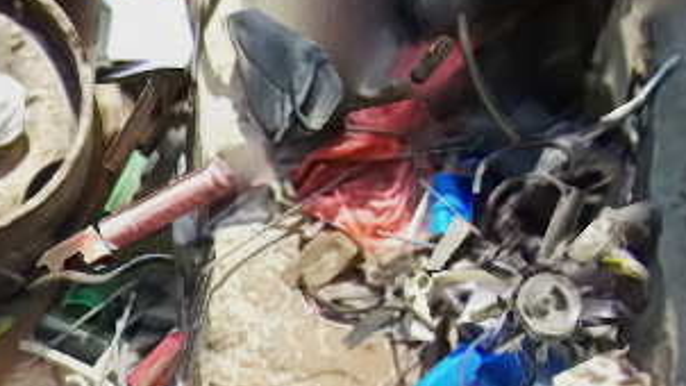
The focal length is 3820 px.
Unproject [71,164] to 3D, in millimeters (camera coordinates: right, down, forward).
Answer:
(-318, -33, 4493)

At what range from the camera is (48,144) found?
14.894ft

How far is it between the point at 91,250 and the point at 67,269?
40 mm

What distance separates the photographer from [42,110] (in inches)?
179.47

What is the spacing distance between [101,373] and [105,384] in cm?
1.5

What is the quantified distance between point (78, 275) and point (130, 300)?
0.069 meters

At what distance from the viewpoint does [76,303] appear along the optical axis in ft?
15.024

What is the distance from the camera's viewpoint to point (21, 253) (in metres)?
4.542

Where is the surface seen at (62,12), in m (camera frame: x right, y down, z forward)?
(-0.336, -0.216, 4.584)

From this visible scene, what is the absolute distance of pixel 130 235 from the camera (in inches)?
177.32

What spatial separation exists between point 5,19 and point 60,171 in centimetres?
23.3

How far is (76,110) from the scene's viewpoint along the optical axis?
4565 millimetres

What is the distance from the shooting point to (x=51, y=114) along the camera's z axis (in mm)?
4557

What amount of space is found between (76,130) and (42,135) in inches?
1.61

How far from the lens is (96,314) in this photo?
4.541 meters

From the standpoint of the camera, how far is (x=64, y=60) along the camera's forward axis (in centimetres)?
459.4

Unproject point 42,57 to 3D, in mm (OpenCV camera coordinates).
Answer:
(-361, -162, 4591)

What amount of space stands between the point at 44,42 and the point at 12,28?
0.042 metres
